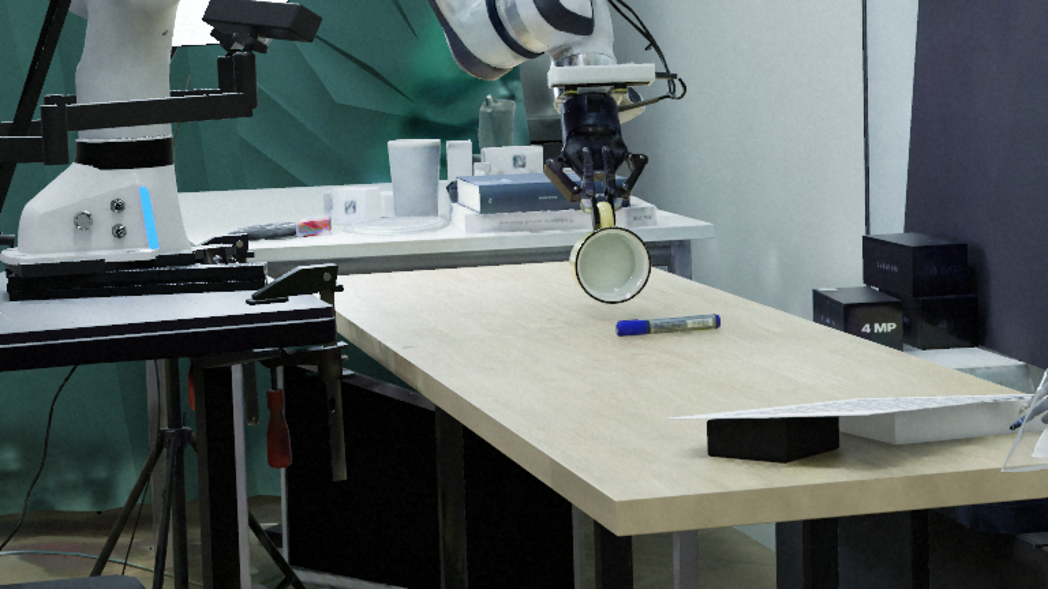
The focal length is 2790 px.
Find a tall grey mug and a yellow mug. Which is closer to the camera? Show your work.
Tall grey mug: pixel (414, 172), depth ≈ 453.2 cm
Yellow mug: pixel (594, 269), depth ≈ 354.5 cm
Comparison: 354.5 < 453.2
Closer to the camera: yellow mug
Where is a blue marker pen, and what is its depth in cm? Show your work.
Pixel: (702, 319)
Edge pixels: (646, 326), (720, 321)
Apparent size = √((720 - 646)² + (326 - 321)²) = 74 px
True size ≈ 9.1 cm
Distance from the camera = focal length · true size / apparent size = 2790 · 9.1 / 74 = 343.1 cm
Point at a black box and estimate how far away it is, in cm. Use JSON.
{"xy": [891, 262], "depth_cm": 418.1}
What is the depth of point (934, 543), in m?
3.803
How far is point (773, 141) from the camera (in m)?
5.250
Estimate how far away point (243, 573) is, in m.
4.257
